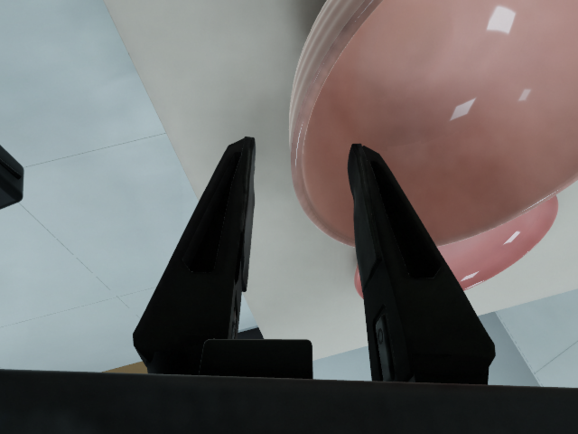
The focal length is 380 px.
camera-to-pixel (368, 155) distance: 114 millimetres
pixel (285, 135) z-depth: 210 millimetres
d(pixel (483, 128), pixel (544, 64)): 37 millimetres
pixel (419, 171) distance to camera: 207 millimetres
pixel (169, 315) / pixel (368, 155) distance: 74 millimetres
d(pixel (419, 171), pixel (285, 135)): 76 millimetres
